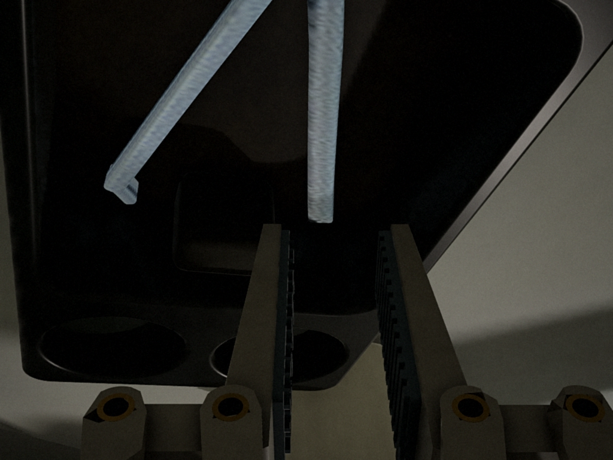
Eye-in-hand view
Pick the nearer of the spot at pixel (287, 454) and the open blue bag clip located at (182, 85). Use a full sentence.
=> Looking at the spot at pixel (287, 454) and the open blue bag clip located at (182, 85), what sits nearer the lens is the open blue bag clip located at (182, 85).
Pick the nearer of the spot at pixel (597, 24) and the spot at pixel (296, 432). Use a full sentence.
=> Looking at the spot at pixel (597, 24) and the spot at pixel (296, 432), what sits nearer the lens is the spot at pixel (597, 24).
Pick the nearer of the spot at pixel (551, 27) and the spot at pixel (550, 415). Use a full sentence.
=> Looking at the spot at pixel (551, 27) and the spot at pixel (550, 415), what sits nearer the lens is the spot at pixel (550, 415).
Pick the nearer of the spot at pixel (117, 104) and the spot at pixel (67, 352). Use a full sentence.
=> Looking at the spot at pixel (117, 104) and the spot at pixel (67, 352), what sits nearer the lens is the spot at pixel (117, 104).
What's the as-the-crow-flies distance from the open blue bag clip located at (182, 85) to the spot at pixel (67, 352)? Use a full sentence.
=> The segment joining the open blue bag clip located at (182, 85) and the spot at pixel (67, 352) has a length of 154 mm.
Determine the distance from the spot at pixel (287, 454) to the spot at pixel (597, 24). Use a full sentence.
=> The direct distance between the spot at pixel (287, 454) and the spot at pixel (597, 24) works out to 291 mm.
